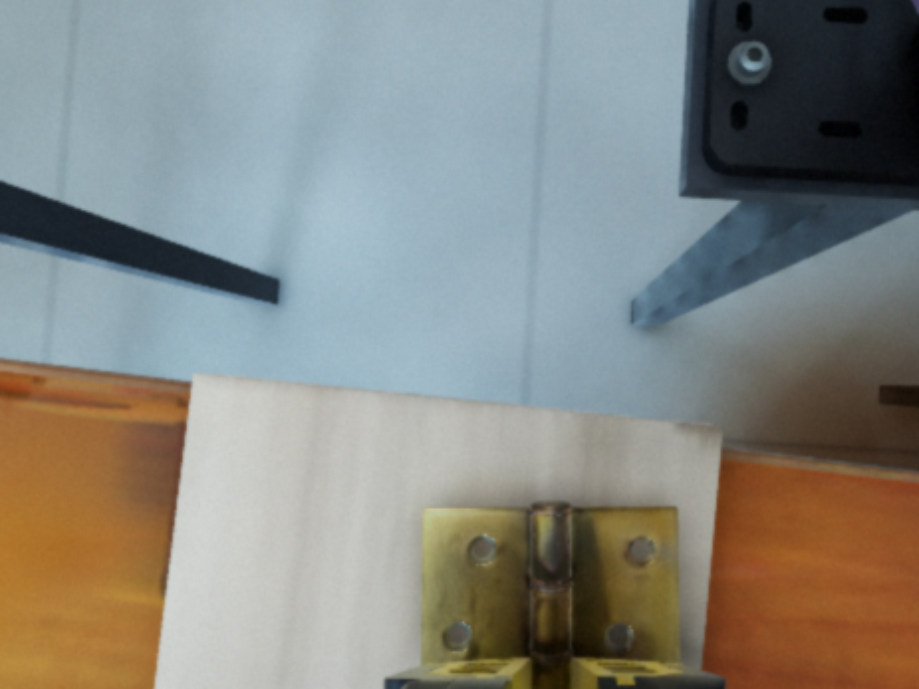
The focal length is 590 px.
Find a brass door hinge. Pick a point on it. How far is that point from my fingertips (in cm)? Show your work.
Where the fingertips would meet: at (551, 681), depth ≈ 17.5 cm
Brass door hinge: at (570, 592), depth ≈ 17.1 cm
Ahead = object depth − fingertip depth = 17.1 − 17.5 = -0.4 cm
Right of the fingertips ≈ 0.6 cm
Down from the fingertips ≈ -2.8 cm
Distance = √(ahead² + right² + down²) = √((-0.4)² + 0.6² + (-2.8)²) = 2.9 cm
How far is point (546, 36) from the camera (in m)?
0.98
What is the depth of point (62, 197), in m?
1.00
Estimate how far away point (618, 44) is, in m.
0.98
